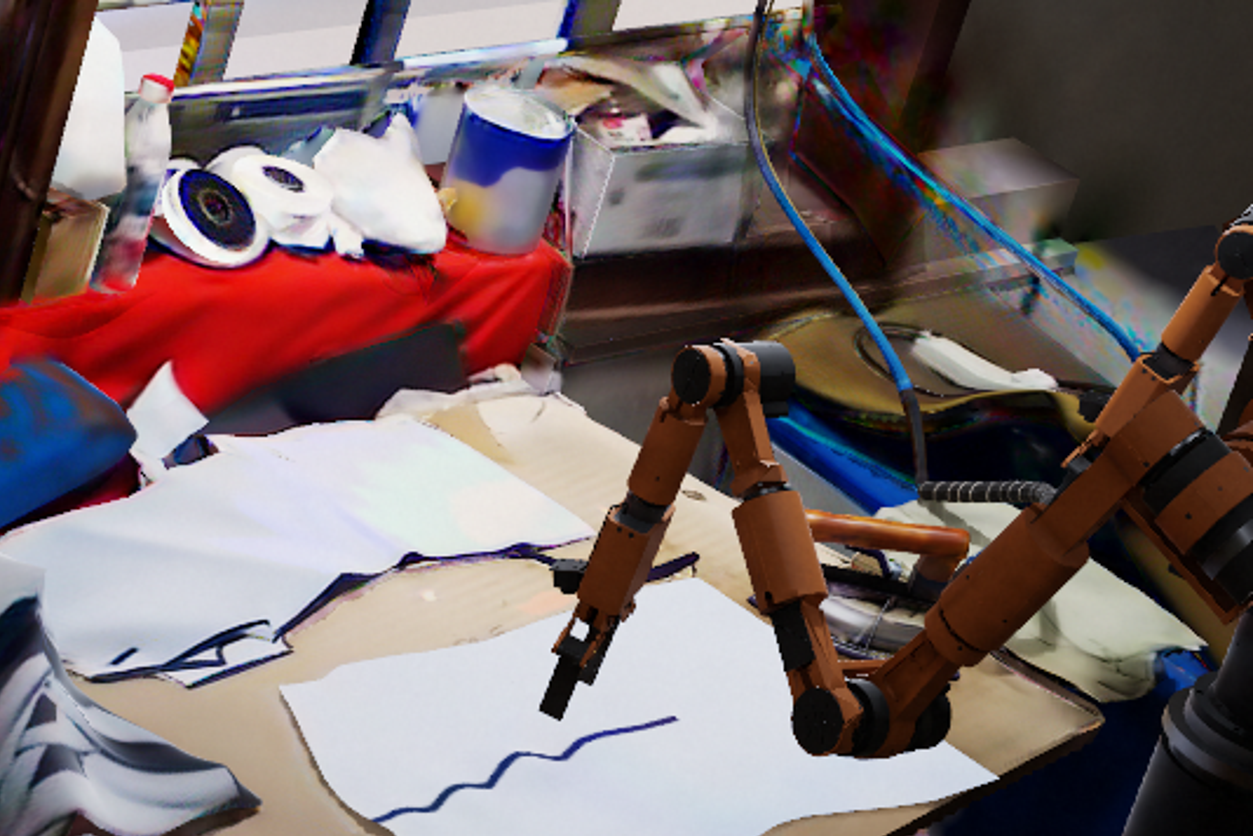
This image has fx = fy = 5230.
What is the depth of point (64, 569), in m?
4.735
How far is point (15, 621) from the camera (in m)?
4.298
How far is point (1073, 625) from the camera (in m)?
5.205
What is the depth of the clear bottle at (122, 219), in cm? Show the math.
Real size ≈ 19.4 cm
Edges: (102, 293), (154, 103)
Size in pixels = √((154 − 102)² + (293 − 103)²) = 197 px
Distance = focal length × real size ÷ size in pixels = 5230 × 19.4 ÷ 197 = 515.0 cm
